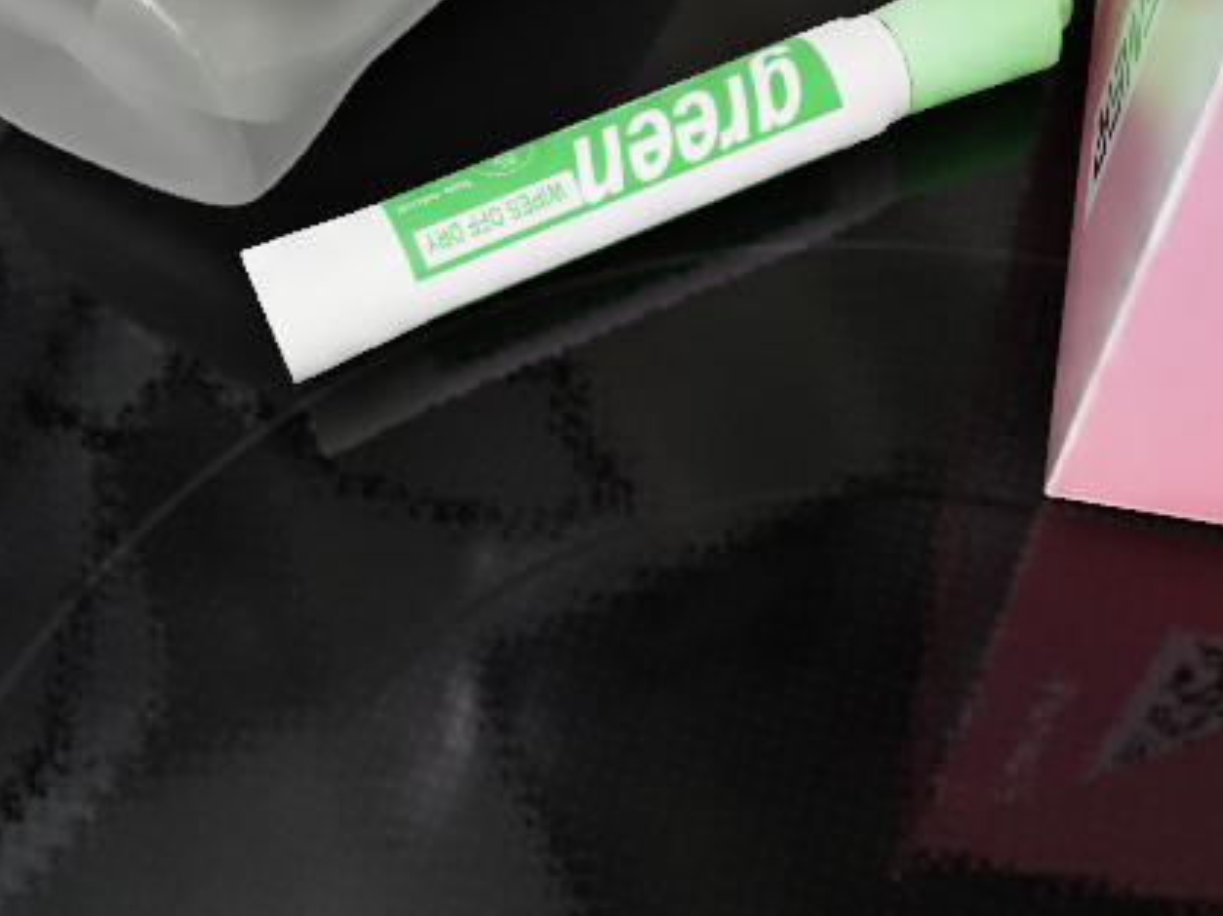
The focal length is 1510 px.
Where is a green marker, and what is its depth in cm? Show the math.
Pixel: (747, 133)
Edge pixels: (267, 318), (897, 48)
Size in pixels = √((897 - 267)² + (318 - 48)²) = 685 px
Real size ≈ 9.3 cm
Depth = focal length · real size / size in pixels = 1510 · 9.3 / 685 = 20.5 cm
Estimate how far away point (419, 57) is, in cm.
23.9
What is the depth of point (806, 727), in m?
0.172
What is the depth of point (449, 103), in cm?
23.3
